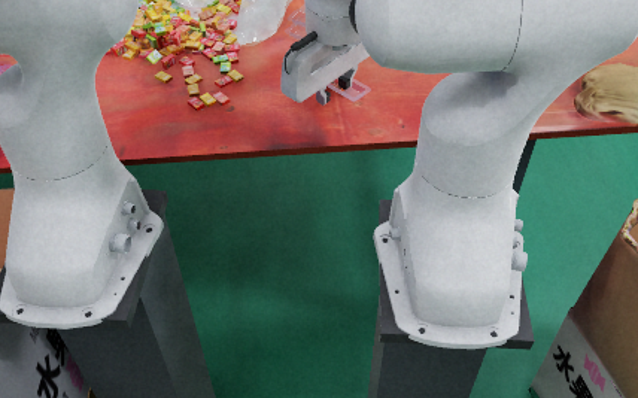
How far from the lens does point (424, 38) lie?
52.2cm

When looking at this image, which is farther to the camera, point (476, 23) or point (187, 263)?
point (187, 263)

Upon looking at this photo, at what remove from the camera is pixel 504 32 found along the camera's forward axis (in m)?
0.521

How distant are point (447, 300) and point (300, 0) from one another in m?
0.744

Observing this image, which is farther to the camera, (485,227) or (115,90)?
(115,90)

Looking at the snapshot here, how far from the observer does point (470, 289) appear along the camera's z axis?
685 millimetres

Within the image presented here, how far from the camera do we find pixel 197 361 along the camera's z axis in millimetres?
1173

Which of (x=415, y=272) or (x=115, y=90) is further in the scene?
(x=115, y=90)

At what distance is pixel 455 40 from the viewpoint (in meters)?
0.523

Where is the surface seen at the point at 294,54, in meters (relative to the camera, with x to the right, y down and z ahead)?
(-0.034, -0.200, 0.877)

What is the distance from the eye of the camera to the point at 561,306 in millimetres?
1557

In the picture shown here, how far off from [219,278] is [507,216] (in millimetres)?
1035

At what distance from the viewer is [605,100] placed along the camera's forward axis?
0.981 meters

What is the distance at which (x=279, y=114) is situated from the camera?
997 millimetres

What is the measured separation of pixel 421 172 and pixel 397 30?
0.210 meters

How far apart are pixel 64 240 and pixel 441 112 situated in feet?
1.416

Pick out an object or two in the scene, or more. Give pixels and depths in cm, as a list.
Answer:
- clear plastic tray (354, 96): 102.5 cm

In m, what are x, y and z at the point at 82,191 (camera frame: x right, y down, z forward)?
(-0.264, -0.008, 0.712)
